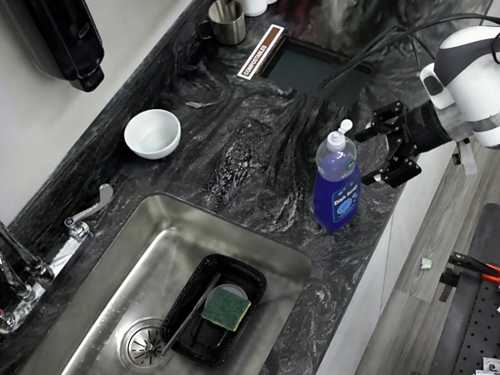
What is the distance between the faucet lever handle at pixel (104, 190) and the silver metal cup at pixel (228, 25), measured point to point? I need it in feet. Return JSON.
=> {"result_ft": 1.7}
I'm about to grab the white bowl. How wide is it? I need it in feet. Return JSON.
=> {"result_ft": 0.4}
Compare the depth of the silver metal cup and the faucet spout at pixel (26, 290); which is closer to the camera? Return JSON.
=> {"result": "faucet spout"}
